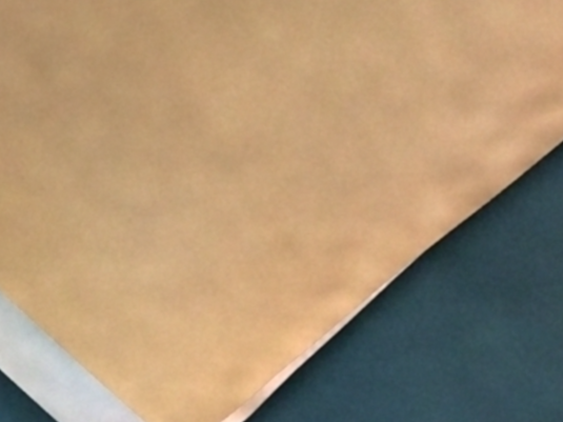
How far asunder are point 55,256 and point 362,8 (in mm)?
67

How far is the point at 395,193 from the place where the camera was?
0.671ft

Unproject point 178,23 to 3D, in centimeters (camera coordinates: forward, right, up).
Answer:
(19.9, -1.6, 2.9)

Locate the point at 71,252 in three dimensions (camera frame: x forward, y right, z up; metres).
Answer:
(0.214, -0.036, -0.007)

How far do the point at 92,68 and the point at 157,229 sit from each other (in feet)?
0.094

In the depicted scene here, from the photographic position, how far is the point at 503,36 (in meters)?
0.194

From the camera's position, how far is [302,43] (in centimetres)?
19.8

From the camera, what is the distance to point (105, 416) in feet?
0.738

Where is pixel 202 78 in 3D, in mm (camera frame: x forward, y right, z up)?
(202, -13, 21)

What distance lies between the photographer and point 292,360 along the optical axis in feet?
0.708

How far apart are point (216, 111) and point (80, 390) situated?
5.9cm

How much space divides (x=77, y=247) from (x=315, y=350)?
45mm

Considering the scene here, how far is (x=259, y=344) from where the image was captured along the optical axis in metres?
0.215

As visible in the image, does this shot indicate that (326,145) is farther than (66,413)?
No

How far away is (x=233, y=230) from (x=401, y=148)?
3.2 centimetres

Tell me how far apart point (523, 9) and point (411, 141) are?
0.027 meters

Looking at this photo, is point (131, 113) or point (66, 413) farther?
point (66, 413)

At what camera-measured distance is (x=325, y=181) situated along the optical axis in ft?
0.673

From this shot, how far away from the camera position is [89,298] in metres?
0.216

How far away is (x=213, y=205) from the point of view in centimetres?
20.8
